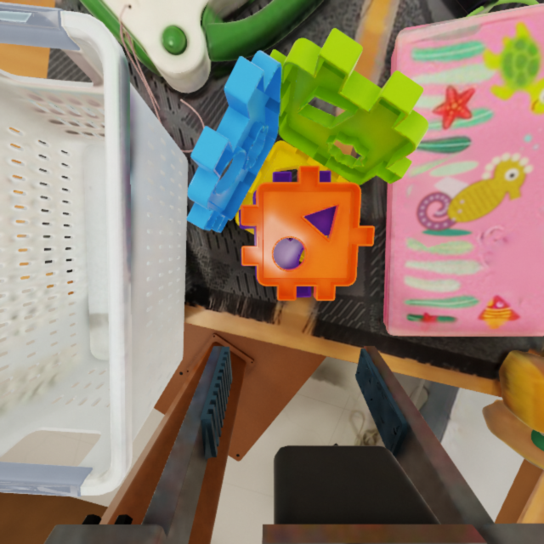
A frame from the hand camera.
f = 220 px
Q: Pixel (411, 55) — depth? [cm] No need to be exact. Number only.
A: 19
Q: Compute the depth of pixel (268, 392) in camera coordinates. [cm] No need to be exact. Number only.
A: 78
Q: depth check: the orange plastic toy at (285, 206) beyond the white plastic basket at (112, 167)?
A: yes
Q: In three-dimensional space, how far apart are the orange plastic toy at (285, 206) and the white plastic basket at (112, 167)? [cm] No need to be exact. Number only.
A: 13
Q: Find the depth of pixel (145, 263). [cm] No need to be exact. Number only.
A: 16
